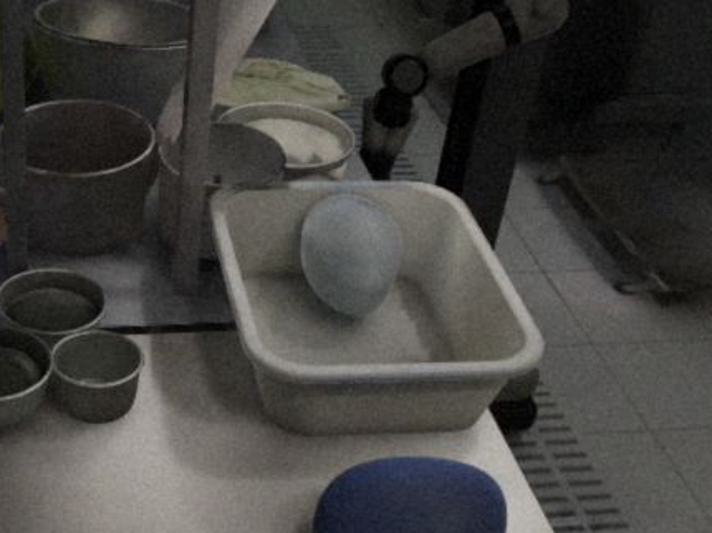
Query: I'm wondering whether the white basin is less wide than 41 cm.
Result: yes
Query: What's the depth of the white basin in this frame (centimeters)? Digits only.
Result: 133
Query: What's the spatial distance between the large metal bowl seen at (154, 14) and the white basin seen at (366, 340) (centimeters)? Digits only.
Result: 70
